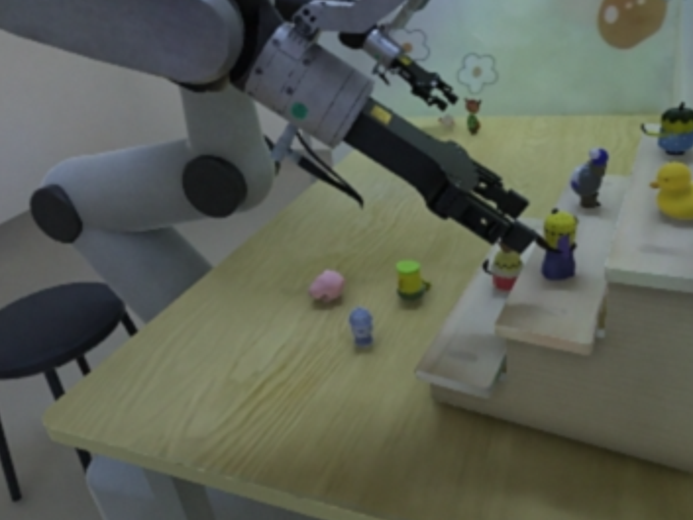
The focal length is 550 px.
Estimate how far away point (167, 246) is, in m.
1.030
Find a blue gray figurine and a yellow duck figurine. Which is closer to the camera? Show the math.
Blue gray figurine: pixel (591, 169), depth ≈ 50.4 cm
Yellow duck figurine: pixel (674, 189), depth ≈ 35.6 cm
Depths: 35.6 < 50.4
Answer: yellow duck figurine
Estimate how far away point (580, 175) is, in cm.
50.8
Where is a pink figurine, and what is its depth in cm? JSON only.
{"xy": [332, 283], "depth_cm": 61.8}
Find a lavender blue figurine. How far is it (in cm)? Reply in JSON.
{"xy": [358, 328], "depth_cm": 54.0}
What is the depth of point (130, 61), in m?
0.329
